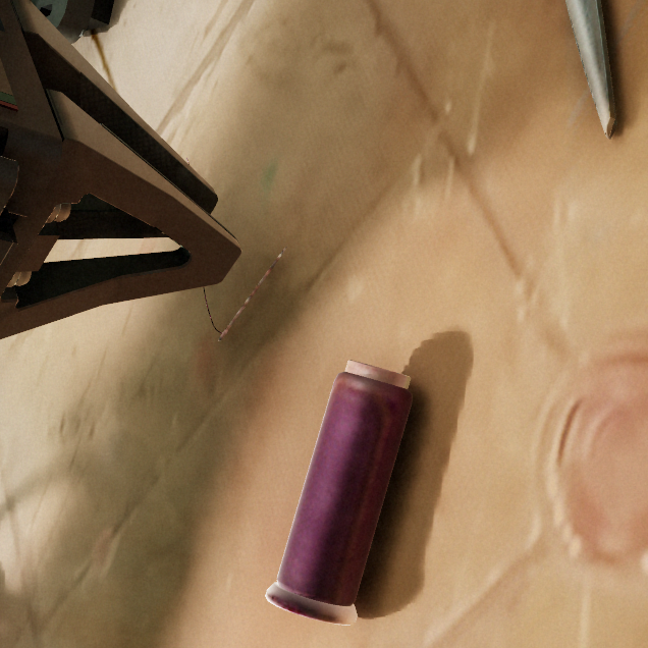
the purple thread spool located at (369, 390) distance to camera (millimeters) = 344
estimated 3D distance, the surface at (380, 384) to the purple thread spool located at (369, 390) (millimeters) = 3
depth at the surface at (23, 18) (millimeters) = 359
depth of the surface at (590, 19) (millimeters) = 330
